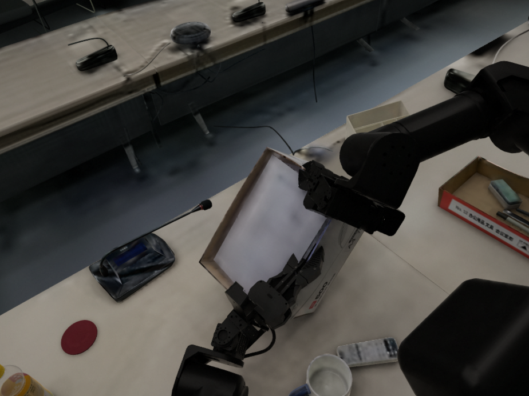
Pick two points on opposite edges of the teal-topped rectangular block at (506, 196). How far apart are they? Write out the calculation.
True span ≈ 10.6 cm
Edges: (491, 180), (516, 207)
Apparent span = sqrt((516 - 491)^2 + (207 - 180)^2) = 37 px
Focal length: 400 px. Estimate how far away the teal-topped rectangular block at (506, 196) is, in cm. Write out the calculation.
Depth = focal length * true span / apparent span = 400 * 10.6 / 37 = 114.6 cm
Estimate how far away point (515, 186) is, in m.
1.255
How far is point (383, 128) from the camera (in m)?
0.608
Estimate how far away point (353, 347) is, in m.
0.937
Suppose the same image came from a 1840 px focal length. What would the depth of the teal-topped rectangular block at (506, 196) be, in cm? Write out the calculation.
Depth = focal length * true span / apparent span = 1840 * 10.6 / 37 = 527.1 cm
